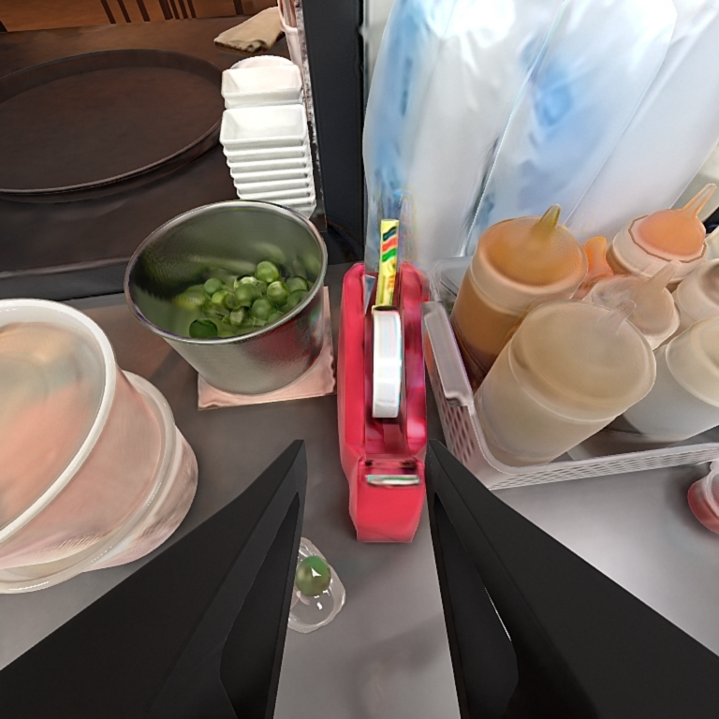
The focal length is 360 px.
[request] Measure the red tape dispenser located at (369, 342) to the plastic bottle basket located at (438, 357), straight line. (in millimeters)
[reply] I'd say 118 mm.
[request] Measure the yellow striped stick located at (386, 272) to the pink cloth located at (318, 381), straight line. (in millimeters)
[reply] I'd say 124 mm.
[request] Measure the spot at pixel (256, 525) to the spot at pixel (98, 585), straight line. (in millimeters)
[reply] I'd say 302 mm.
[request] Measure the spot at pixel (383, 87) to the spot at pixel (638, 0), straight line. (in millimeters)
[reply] I'd say 139 mm.
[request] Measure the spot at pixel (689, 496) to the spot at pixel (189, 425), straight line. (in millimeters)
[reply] I'd say 428 mm.
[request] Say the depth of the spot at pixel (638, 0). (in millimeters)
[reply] 191 mm, roughly.
